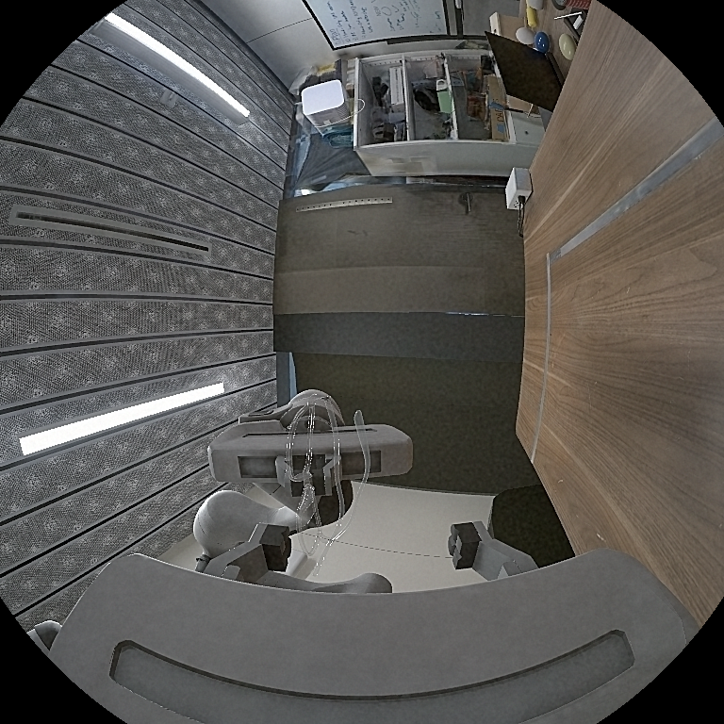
> Quick one: fingertip distance to the glasses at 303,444?
100 mm
> Quick one: fingertip distance to the surface at 643,232?
375 mm
> Quick one: fingertip distance to the surface at 612,282?
400 mm
